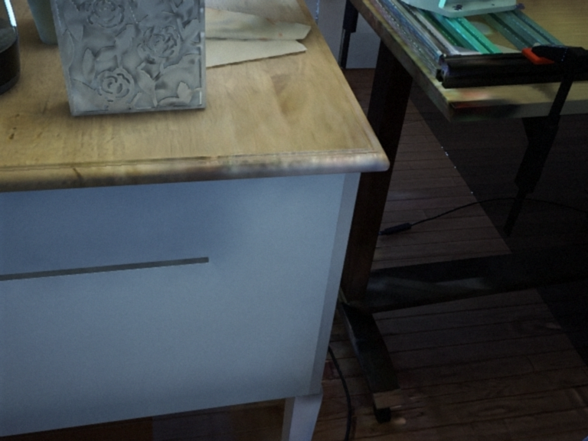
Prompt: Which is nearer to us in this shot, the white towel at (264, 40) or the napkin holder at (90, 37)?
a: the napkin holder
b: the white towel
Response: a

Prompt: What distance separates the point at (161, 184) from the camera?
a: 0.15 m
b: 0.70 m
c: 0.07 m
d: 0.32 m
Response: b

Prompt: How far does the camera sit from the point at (474, 192)?
a: 1.51 m
b: 2.21 m
Response: b

Prompt: Quick one: the point at (255, 69) nearer the lens than the point at (486, 358)?
a: No
b: Yes
Response: b

Prompt: From where the camera is, is the point at (505, 404) the more distant one compared to the point at (541, 311)?
a: No
b: Yes
Response: a

